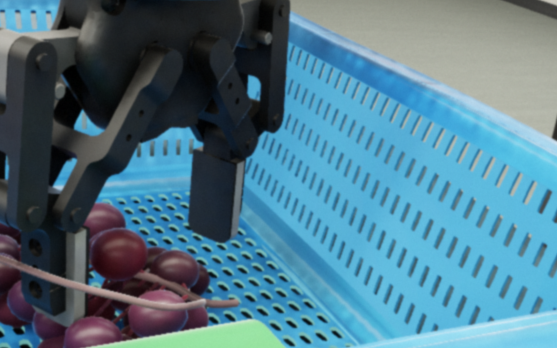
farther object (the spot at pixel (376, 107) | the spot at pixel (515, 282)): The spot at pixel (376, 107).
more remote of the spot at pixel (350, 110) and the spot at pixel (134, 337): The spot at pixel (350, 110).
camera range to the spot at pixel (322, 48): 42.7 cm.
camera depth of the spot at pixel (117, 287): 33.5 cm.
camera depth of the spot at pixel (56, 254): 29.8 cm.
distance the spot at pixel (350, 110) to the spot at pixel (515, 282): 12.3 cm.
